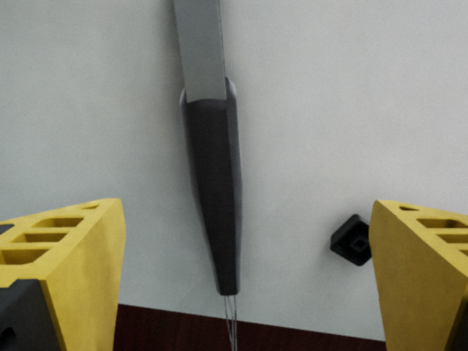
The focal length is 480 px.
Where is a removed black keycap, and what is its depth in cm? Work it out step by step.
Location: (355, 238)
Edge pixels: (344, 258), (367, 220)
Size in the image = √((367 − 344)² + (258 − 220)²) = 44 px
Physical size ≈ 1.8 cm
Depth = focal length × physical size ÷ size in the image = 480 × 1.8 ÷ 44 = 19.6 cm
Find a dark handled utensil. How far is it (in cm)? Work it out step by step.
Location: (223, 210)
Edge pixels: (189, 176), (242, 172)
Size in the image = √((242 − 189)² + (176 − 172)²) = 53 px
Physical size ≈ 1.7 cm
Depth = focal length × physical size ÷ size in the image = 480 × 1.7 ÷ 53 = 15.4 cm
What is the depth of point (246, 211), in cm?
19.3
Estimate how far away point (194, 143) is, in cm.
14.9
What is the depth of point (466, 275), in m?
0.085
